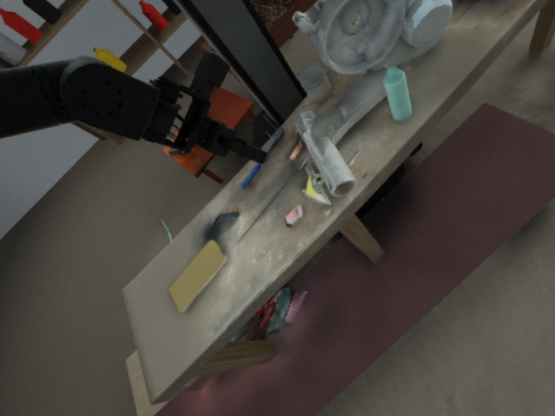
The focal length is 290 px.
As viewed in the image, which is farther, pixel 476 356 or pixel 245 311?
pixel 476 356

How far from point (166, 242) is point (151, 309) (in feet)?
3.604

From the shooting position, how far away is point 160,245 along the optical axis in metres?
1.744

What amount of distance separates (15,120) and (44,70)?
0.074m

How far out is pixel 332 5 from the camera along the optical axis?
432 mm

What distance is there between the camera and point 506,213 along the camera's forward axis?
808 mm

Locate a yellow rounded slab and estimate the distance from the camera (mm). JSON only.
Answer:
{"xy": [211, 258], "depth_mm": 645}

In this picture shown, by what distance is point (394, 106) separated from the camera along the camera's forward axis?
0.512m

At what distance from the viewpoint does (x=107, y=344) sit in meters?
1.670

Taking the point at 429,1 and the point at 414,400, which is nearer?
the point at 429,1

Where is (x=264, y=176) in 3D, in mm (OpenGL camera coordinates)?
(-27, 77, -666)

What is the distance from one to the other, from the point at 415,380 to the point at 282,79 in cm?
106.2

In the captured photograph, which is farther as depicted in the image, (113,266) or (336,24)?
(113,266)

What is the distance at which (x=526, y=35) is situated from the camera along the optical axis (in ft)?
3.687

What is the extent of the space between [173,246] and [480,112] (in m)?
1.048

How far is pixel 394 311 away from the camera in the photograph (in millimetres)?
871

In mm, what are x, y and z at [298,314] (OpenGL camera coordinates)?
(76, -351, -1008)

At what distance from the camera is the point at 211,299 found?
24.45 inches
